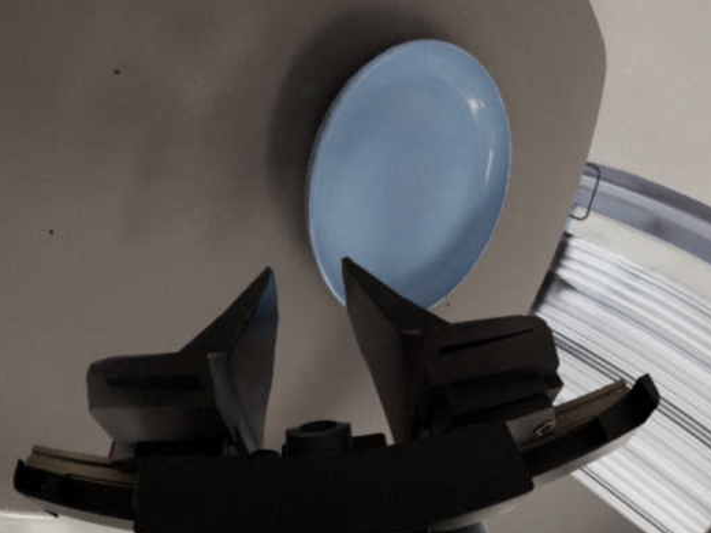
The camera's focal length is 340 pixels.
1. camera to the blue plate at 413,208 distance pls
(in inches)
About 9.7 in.
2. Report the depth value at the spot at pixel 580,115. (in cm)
About 40.7 cm.
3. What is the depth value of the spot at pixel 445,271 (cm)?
About 29.0 cm.
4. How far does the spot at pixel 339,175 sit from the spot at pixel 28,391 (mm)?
About 233 mm.
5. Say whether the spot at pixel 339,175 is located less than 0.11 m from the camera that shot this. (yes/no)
No.
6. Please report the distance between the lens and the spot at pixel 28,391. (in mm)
About 122 mm.
